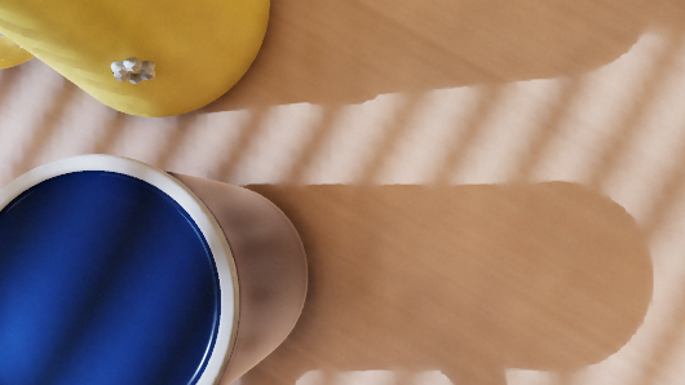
Please determine whether the dark blue mug located at <51, 312> is closer to the camera than point <451, 207>.
=> yes
distance camera point <128, 159>
Report lengths in m. Digits only.
=> 0.146
How far from the camera would you say point <200, 216> is (m)? Digits only.
=> 0.141
Tell me the distance from the viewpoint to point <277, 115>. Report lengths in m. Digits only.
=> 0.240
If I'm looking through this camera, how far away is point <65, 238> (m)? Digits only.
=> 0.150
how far away is point <495, 265> from the camera in this shot
Report lengths in m. Digits only.
=> 0.222
